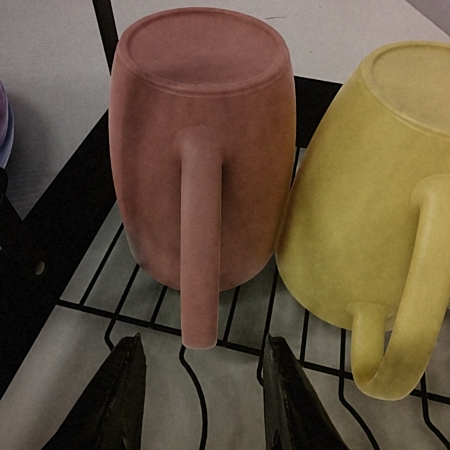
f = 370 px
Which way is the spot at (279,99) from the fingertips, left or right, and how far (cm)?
right by 2.3 centimeters
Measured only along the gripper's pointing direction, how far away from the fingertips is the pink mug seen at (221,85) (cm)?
about 5.2 centimeters
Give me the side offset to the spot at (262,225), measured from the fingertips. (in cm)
right by 2.1 centimeters
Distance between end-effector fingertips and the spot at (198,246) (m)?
about 0.032 meters
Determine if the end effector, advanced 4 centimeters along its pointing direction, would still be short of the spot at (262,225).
yes
